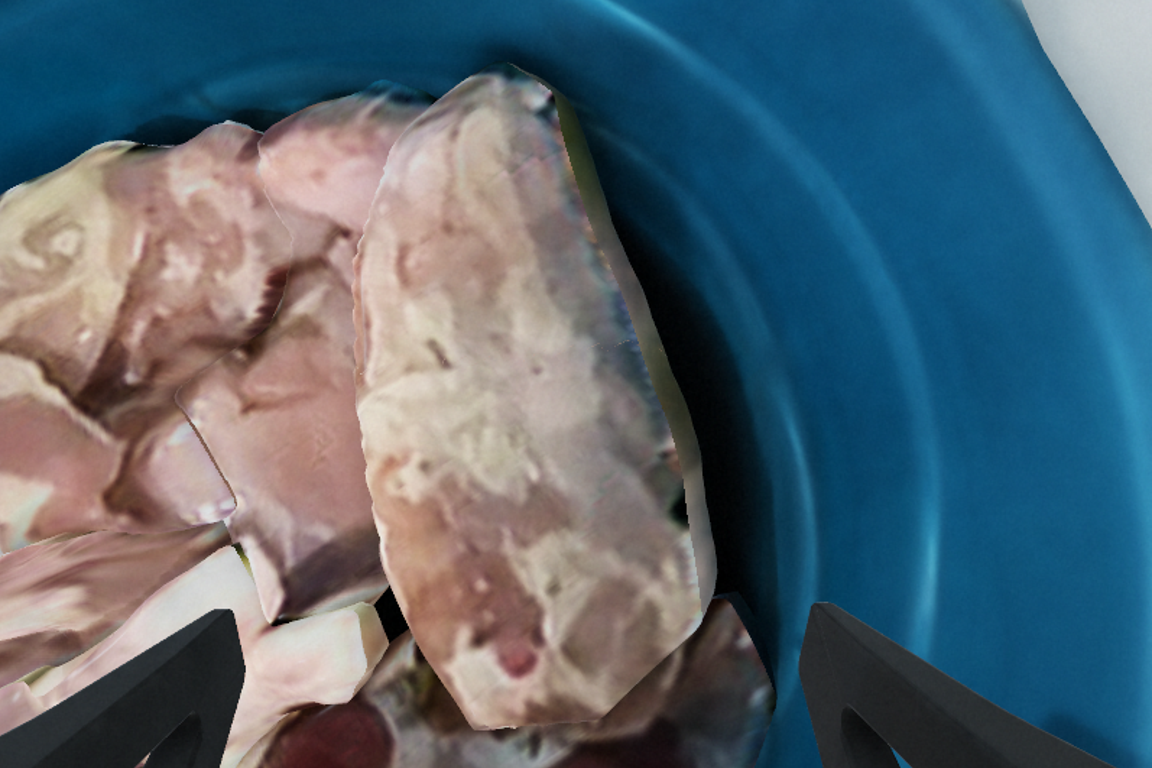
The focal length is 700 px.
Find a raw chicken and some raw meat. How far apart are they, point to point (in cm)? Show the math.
Raw chicken: pixel (139, 248), depth: about 22.9 cm
Raw meat: pixel (583, 491), depth: about 20.9 cm
Gap across the image: about 16.2 cm
Depth gap = 22.9 - 20.9 = 2.0 cm
Distance = sqrt(gap across the image^2 + depth gap^2) = sqrt(16.2^2 + 2.0^2) = 16.3 cm
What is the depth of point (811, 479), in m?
0.23
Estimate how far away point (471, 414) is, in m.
0.21
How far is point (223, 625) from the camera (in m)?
0.10
